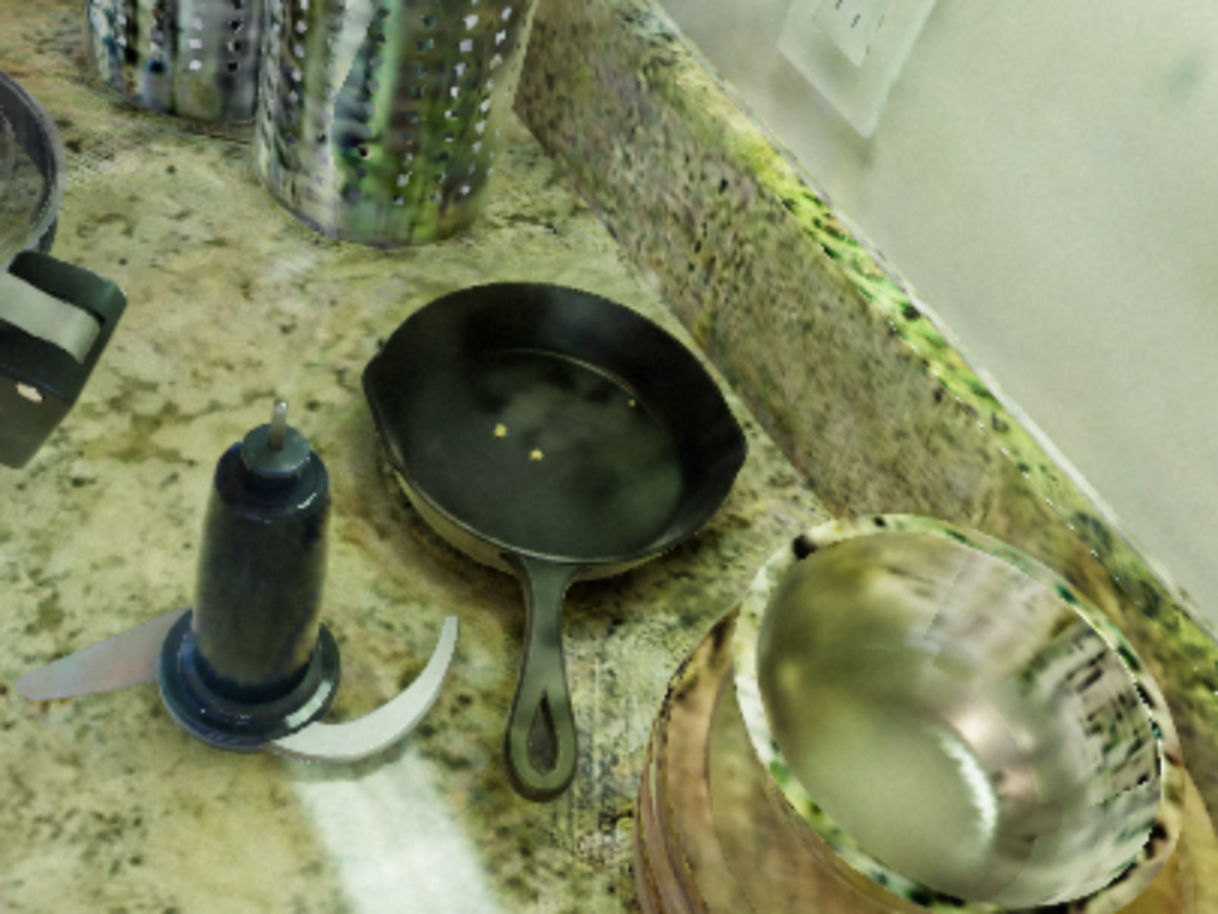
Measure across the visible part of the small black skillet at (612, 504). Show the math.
Physical size ≈ 12.7 cm
Edges: (472, 557), (745, 455)
Size in pixels = √((745 − 472)² + (557 − 455)²) = 291 px
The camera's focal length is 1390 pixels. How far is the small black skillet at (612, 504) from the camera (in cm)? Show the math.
Depth = focal length × physical size / size in pixels = 1390 × 12.7 / 291 = 60.7 cm
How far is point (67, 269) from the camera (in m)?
0.277
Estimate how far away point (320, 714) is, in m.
0.495
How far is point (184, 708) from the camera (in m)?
0.484
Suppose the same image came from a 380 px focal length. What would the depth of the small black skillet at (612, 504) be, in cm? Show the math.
Depth = focal length × physical size / size in pixels = 380 × 12.7 / 291 = 16.6 cm
